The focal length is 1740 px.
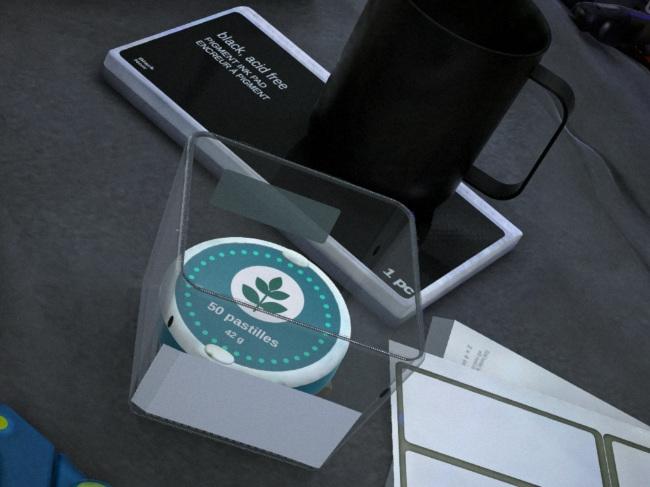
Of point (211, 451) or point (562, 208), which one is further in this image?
point (562, 208)

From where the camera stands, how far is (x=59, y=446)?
25.34 inches

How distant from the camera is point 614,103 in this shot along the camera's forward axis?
1008 millimetres

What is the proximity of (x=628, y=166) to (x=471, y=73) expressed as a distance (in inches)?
9.54

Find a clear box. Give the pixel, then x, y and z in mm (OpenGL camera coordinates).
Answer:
(226, 388), at (-37, -55, -655)

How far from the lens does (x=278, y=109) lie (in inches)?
33.61

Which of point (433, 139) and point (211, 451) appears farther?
point (433, 139)

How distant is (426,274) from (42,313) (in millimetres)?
194

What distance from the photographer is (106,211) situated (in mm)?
761

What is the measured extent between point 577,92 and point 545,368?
9.60 inches

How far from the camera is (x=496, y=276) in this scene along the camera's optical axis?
0.86 metres

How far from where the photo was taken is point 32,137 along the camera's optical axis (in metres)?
0.78

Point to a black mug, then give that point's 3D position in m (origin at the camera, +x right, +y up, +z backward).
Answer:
[454,79], at (0.057, 0.072, -0.768)

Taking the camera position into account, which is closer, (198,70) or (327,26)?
(198,70)

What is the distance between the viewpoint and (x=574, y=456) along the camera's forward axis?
0.77m

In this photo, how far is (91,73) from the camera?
0.83 m

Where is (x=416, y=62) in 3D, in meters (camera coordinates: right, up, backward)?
(0.040, 0.080, -0.768)

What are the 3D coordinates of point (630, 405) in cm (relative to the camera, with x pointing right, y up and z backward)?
(14.5, -7.7, -82.7)

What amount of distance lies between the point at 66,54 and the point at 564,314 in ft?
0.90
